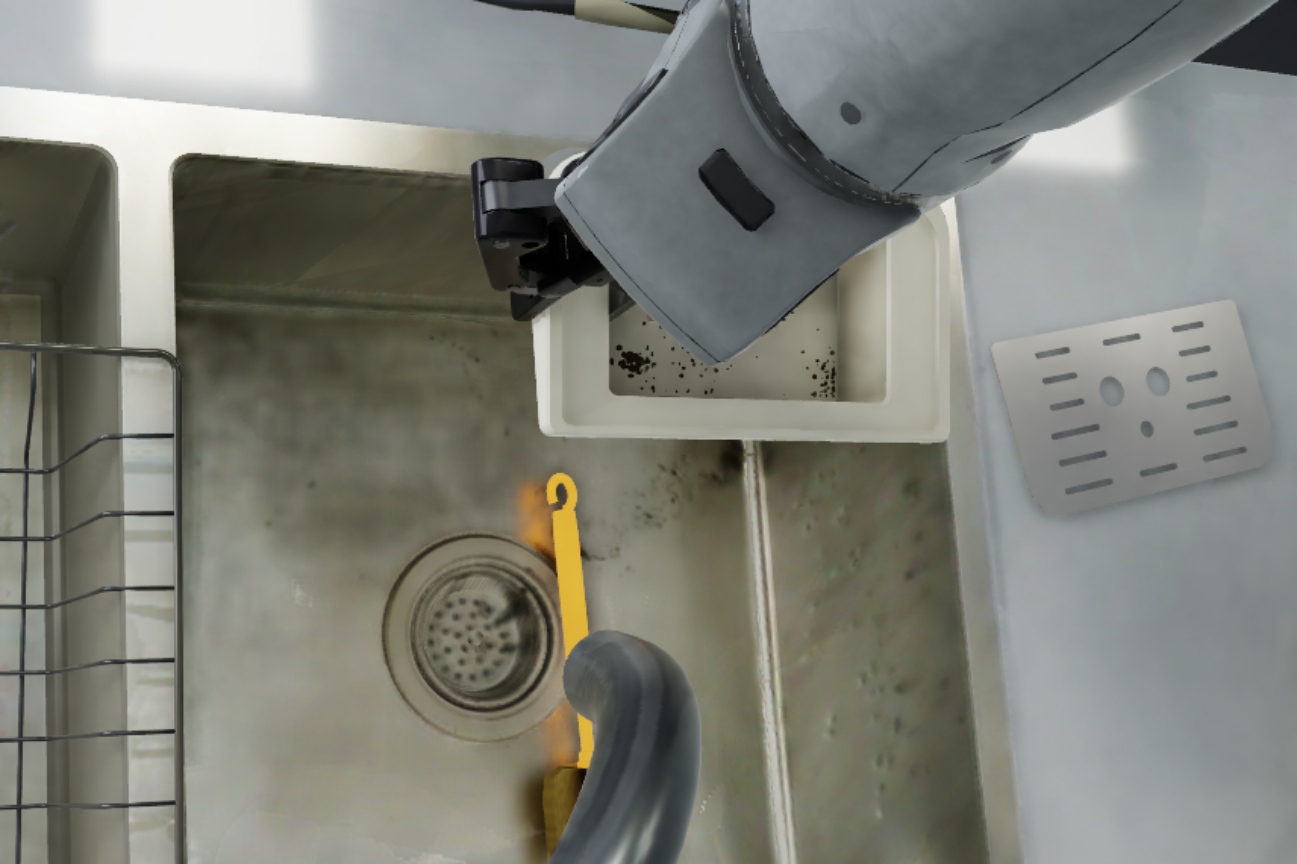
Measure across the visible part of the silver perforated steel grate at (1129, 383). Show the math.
True span: about 9.2 cm
Edge pixels: (1114, 321), (1155, 492)
Span in pixels = sqrt((1155 - 1114)^2 + (492 - 321)^2) = 176 px
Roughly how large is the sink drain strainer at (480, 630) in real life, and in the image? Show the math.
True span: about 7.7 cm
Edge pixels: (480, 565), (480, 707)
Span in pixels = 707 - 565 = 142 px
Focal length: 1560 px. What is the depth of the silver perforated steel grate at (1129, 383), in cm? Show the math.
Distance = focal length * true span / span in pixels = 1560 * 9.2 / 176 = 81.5 cm
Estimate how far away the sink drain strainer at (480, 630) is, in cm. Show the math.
Distance = focal length * true span / span in pixels = 1560 * 7.7 / 142 = 84.6 cm
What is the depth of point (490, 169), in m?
0.498
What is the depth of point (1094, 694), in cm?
77.4
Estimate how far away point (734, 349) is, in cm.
39.9
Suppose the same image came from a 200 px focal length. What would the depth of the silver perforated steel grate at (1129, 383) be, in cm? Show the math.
Distance = focal length * true span / span in pixels = 200 * 9.2 / 176 = 10.5 cm
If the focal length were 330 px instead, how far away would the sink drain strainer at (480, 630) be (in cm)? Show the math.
Distance = focal length * true span / span in pixels = 330 * 7.7 / 142 = 17.9 cm
